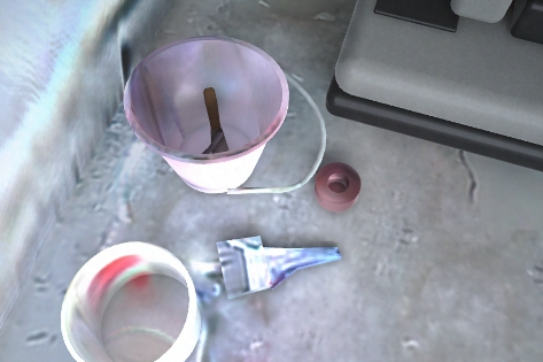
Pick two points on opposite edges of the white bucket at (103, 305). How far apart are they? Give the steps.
True size ≈ 18.6 cm
Opposite edges: (61, 325), (196, 298)
Size in pixels = sqrt((196 - 61)^2 + (325 - 298)^2) = 138 px
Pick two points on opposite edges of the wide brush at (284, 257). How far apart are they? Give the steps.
True size ≈ 21.0 cm
Opposite edges: (221, 270), (337, 247)
Size in pixels = sqrt((337 - 221)^2 + (270 - 247)^2) = 118 px
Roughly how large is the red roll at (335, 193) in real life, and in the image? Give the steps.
True size ≈ 9.2 cm
Opposite edges: (331, 211), (343, 163)
Size in pixels = sqrt((343 - 331)^2 + (211 - 163)^2) = 49 px
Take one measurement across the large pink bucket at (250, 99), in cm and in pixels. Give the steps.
True size ≈ 25.5 cm
Opposite edges: (176, 173), (277, 63)
Size in pixels = sqrt((277 - 176)^2 + (173 - 63)^2) = 149 px
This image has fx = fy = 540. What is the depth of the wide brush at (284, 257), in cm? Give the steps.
Depth = focal length * true size / size in pixels = 540 * 21.0 / 118 = 96.1 cm
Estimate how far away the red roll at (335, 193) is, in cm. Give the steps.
Depth = focal length * true size / size in pixels = 540 * 9.2 / 49 = 101.4 cm
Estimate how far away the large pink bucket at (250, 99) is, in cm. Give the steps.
Depth = focal length * true size / size in pixels = 540 * 25.5 / 149 = 92.4 cm
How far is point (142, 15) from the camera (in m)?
1.106
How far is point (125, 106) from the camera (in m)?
0.874
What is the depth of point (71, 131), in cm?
96.6
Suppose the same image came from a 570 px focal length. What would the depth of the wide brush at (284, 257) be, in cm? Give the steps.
Depth = focal length * true size / size in pixels = 570 * 21.0 / 118 = 101.4 cm
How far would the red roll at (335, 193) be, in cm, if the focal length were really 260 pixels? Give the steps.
Depth = focal length * true size / size in pixels = 260 * 9.2 / 49 = 48.8 cm
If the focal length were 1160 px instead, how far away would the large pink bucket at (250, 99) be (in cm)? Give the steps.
Depth = focal length * true size / size in pixels = 1160 * 25.5 / 149 = 198.5 cm
